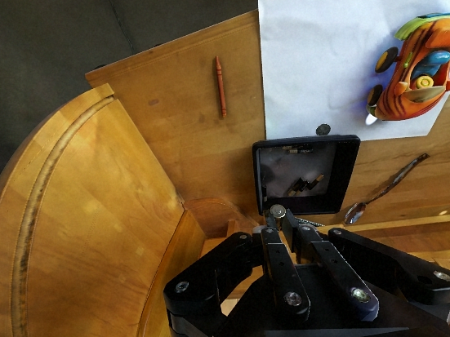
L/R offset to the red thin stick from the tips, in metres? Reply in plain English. Should be 0.064 m to the left.
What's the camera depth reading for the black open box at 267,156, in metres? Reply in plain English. The camera is 0.355 m from the black open box at 267,156.
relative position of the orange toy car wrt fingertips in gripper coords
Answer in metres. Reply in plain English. It's 0.179 m to the right, 0.167 m up and 0.091 m forward.
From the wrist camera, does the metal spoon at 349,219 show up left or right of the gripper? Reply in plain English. For the metal spoon, it's right.
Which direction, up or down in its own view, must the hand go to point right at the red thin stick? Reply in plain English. That's a move up.
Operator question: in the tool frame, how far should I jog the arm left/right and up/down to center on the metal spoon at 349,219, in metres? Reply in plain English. In the gripper's frame, pointing the fingers straight at the metal spoon at 349,219 calls for a shift of 0.227 m to the right and 0.116 m down.
